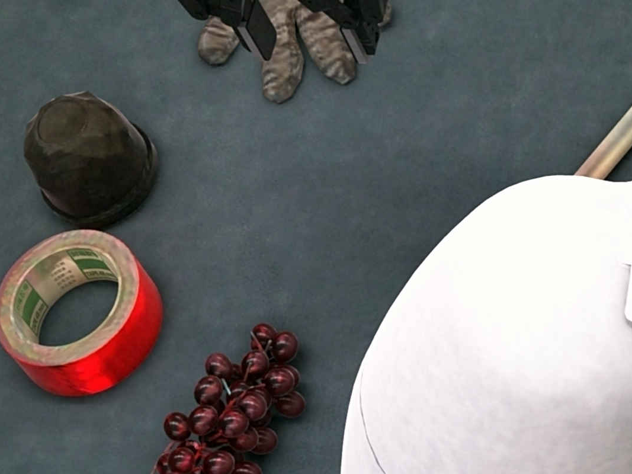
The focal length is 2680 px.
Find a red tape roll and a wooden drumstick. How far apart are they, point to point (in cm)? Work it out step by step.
Red tape roll: at (26, 294), depth ~ 178.5 cm
Wooden drumstick: at (599, 170), depth ~ 171.2 cm
Gap in the image plane ~ 38.4 cm
Depth gap = 178.5 - 171.2 = 7.3 cm
Distance = sqrt(gap in the image plane**2 + depth gap**2) = sqrt(38.4**2 + 7.3**2) = 39.1 cm
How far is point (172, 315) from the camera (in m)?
1.776
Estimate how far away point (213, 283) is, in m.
1.779
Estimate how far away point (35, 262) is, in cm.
178.0
